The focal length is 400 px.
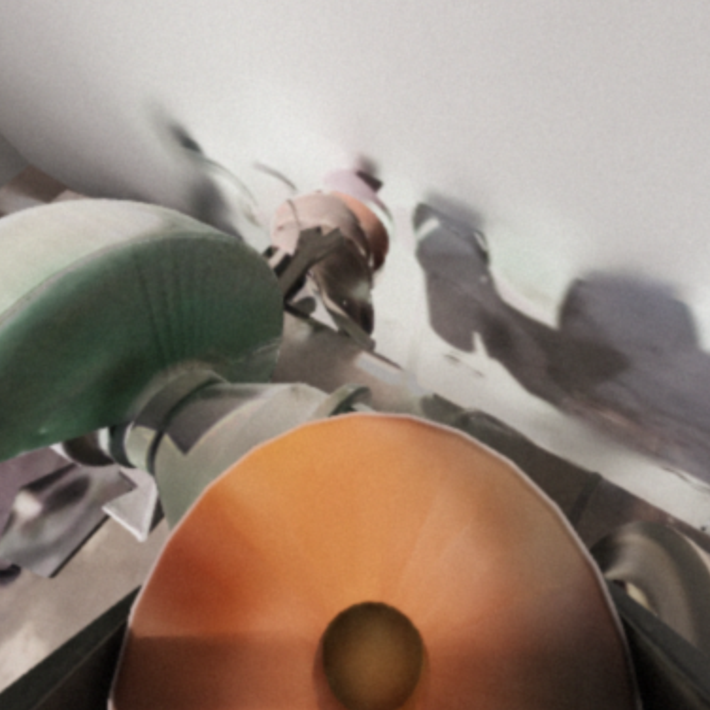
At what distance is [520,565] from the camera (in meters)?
0.074

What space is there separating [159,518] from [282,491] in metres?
0.274

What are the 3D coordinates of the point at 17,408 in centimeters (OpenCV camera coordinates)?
(-13.4, 2.0, 16.3)

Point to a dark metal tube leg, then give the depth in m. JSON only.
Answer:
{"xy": [14, 569], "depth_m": 1.447}

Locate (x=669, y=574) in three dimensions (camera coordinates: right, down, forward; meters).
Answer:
(0.134, 0.093, 0.170)

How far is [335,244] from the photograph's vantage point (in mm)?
460

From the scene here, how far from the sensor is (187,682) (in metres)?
0.070

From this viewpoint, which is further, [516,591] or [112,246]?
[112,246]

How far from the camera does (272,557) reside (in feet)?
0.252

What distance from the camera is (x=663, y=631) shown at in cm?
6.9

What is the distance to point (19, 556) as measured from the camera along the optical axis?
341 mm

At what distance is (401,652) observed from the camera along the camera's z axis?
0.081 m

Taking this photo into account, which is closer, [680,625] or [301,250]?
[680,625]

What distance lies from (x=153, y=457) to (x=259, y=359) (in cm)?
12.3

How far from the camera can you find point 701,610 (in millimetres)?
146

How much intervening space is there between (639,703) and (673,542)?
144 millimetres

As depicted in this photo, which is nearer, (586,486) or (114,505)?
(114,505)

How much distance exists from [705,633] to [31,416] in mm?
268
